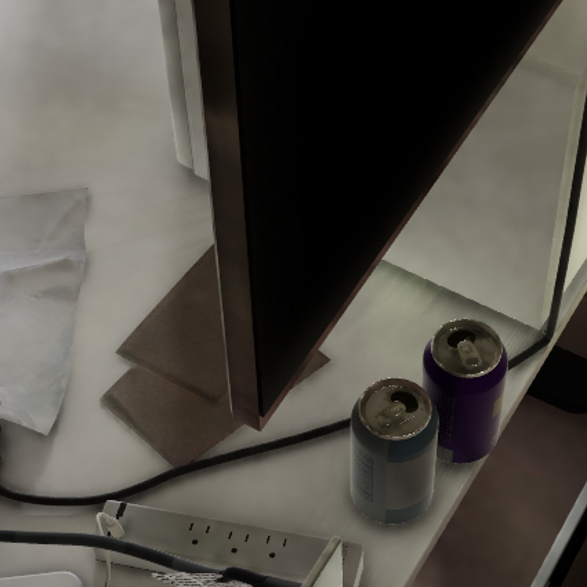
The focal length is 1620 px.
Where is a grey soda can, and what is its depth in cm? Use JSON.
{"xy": [377, 491], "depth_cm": 123.3}
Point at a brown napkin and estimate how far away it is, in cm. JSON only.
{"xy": [174, 437], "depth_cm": 132.4}
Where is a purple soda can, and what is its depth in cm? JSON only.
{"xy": [468, 348], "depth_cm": 123.9}
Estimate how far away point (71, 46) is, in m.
1.62
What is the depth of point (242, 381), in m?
0.74
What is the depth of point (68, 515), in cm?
128.0
